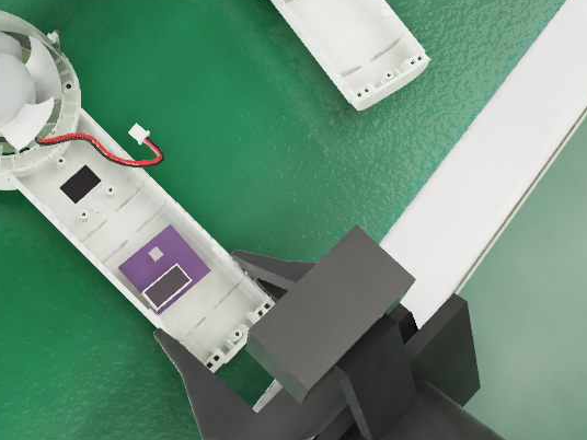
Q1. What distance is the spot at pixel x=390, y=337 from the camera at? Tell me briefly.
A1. The depth is 0.250 meters.

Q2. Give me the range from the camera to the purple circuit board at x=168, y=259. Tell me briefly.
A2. Close to 0.380 meters.

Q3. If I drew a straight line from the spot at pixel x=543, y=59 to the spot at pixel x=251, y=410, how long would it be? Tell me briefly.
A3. Close to 0.249 meters.

